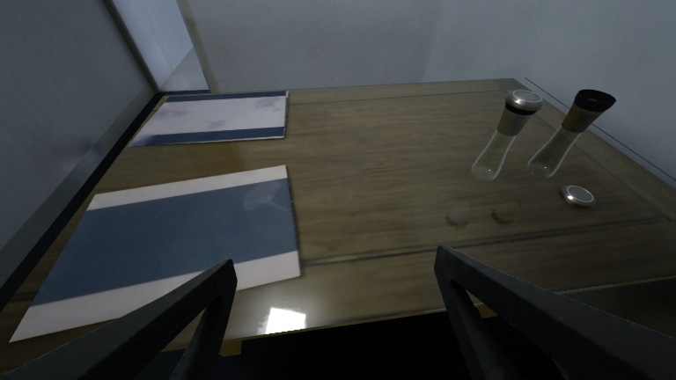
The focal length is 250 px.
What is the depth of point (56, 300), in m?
0.407
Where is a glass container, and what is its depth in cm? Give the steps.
Location: (498, 145)
Endpoints: (476, 177), (519, 109)
Span in pixels = sqrt((519 - 476)^2 + (177 - 109)^2) = 80 px
Real span ≈ 17.7 cm
Depth = focal length * real span / span in pixels = 250 * 17.7 / 80 = 55.3 cm
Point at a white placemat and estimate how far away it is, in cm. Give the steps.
Location: (224, 124)
Endpoints: (148, 121), (286, 113)
Span in pixels = sqrt((286 - 148)^2 + (121 - 113)^2) = 138 px
Real span ≈ 42.9 cm
Depth = focal length * real span / span in pixels = 250 * 42.9 / 138 = 77.7 cm
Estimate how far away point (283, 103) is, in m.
0.856
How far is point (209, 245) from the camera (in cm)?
47.6
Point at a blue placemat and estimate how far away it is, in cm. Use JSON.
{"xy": [184, 229], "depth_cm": 50.2}
